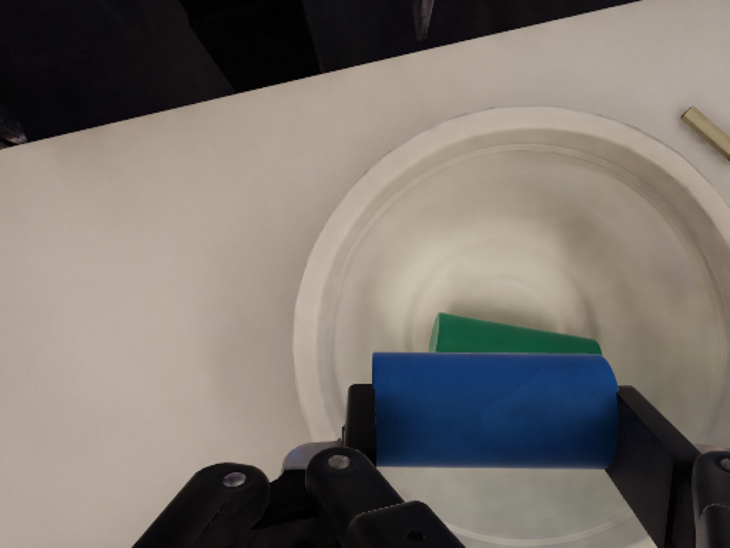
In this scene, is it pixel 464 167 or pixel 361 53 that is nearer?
pixel 464 167

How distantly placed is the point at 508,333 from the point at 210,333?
122 millimetres

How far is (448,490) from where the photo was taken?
230mm

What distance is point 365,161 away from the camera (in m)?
0.27

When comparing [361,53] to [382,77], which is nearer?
[382,77]

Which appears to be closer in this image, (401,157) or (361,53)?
(401,157)

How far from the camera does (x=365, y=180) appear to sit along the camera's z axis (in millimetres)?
204

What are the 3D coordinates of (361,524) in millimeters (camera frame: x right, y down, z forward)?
(-1, 36, 90)

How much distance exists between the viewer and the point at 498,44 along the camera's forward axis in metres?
0.27

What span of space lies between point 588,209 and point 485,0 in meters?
0.90

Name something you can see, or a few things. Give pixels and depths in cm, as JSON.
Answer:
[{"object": "stick", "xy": [720, 139], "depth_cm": 25.8}, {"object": "blue block", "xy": [441, 390], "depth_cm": 15.2}]

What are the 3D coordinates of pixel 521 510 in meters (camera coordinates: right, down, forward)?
(0.056, 0.085, 0.226)

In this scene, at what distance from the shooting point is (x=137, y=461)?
26.2cm

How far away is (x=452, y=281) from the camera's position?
0.839 ft

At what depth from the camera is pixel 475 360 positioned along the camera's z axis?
6.27 inches

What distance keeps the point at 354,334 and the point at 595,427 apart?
0.11 meters

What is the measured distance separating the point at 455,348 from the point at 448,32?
0.92 metres

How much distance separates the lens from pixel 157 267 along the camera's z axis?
0.872 feet
